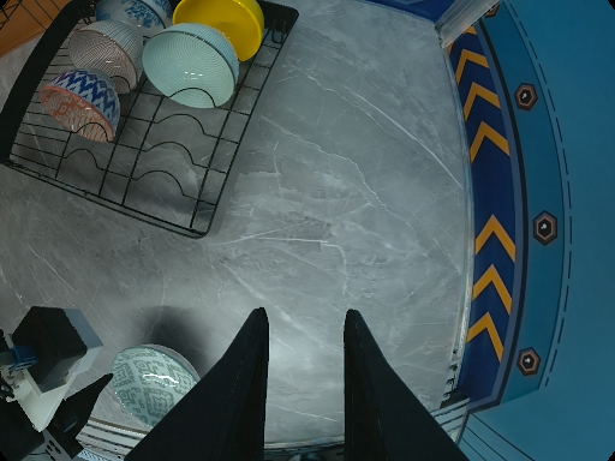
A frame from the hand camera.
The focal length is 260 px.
Teleop check — nudging the hand 0.2m forward, would it still be short of the black dish rack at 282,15?
Yes.
What is the remaining forward travel for the fingers to reach the light green ceramic bowl at 216,72? No need to be exact.
0.24m.
Given the gripper's current pointing direction, how far ahead of the fingertips is the spot at pixel 282,102? No need to be exact.
0.27m.
Left/right offset of the spot at pixel 517,322 with respect to the end effector? No need to be exact.
0.31m to the right.
How far in front of the tool tip does the spot at pixel 100,321 sit along the tool axis, ignoring sideways offset? No need to be exact.
0.07m.
